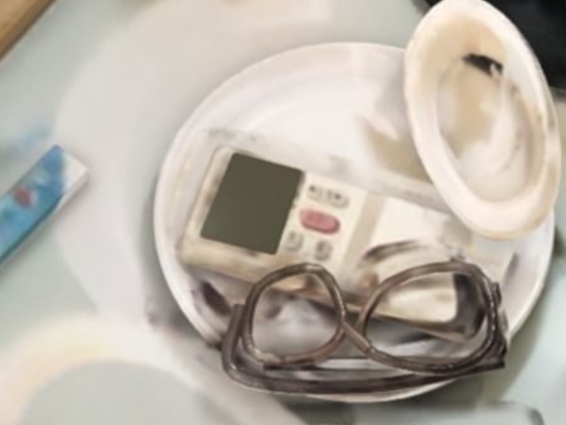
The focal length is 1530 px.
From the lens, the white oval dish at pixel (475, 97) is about 73.4 cm away.
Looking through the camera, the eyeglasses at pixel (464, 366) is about 67.6 cm away.
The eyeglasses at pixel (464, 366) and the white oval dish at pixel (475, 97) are 13.7 cm apart.
